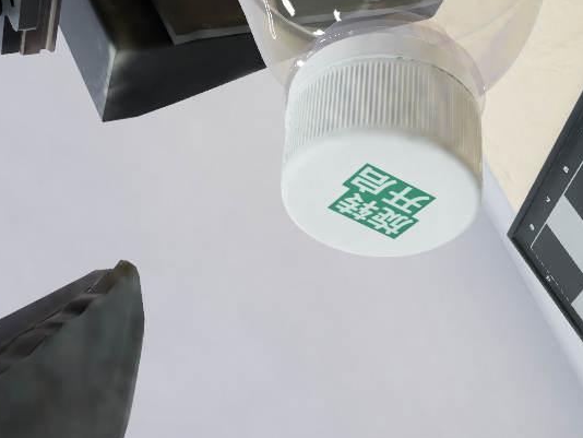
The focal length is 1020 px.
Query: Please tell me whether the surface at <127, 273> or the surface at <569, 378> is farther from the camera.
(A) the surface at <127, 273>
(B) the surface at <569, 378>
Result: B
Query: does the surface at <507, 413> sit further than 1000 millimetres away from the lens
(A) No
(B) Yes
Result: A
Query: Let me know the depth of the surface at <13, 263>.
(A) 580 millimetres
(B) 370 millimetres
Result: A
